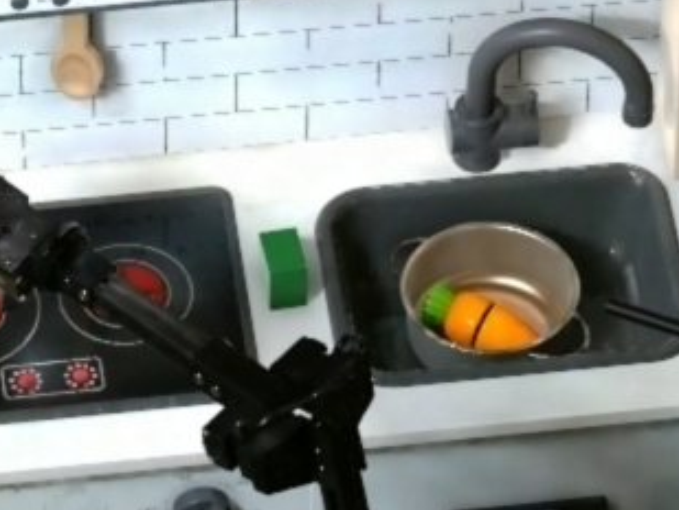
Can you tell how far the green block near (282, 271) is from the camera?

Around 4.22 metres

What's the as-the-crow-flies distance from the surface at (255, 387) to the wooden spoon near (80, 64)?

Around 0.43 metres

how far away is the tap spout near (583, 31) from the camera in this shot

Around 4.22 metres

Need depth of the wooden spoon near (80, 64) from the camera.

Around 4.23 metres

